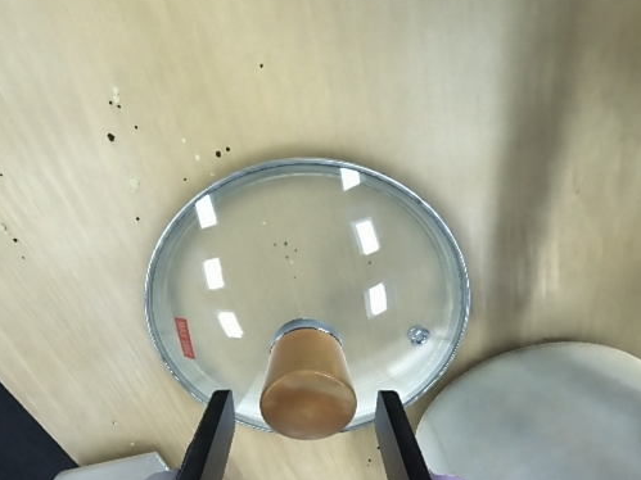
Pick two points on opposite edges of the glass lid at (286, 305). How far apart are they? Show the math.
True size ≈ 16.4 cm
Opposite edges: (165, 366), (447, 225)
Apparent size = √((447 − 165)² + (366 − 225)²) = 315 px
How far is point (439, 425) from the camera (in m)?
0.148
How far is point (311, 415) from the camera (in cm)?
8.8
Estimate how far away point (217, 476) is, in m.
0.080
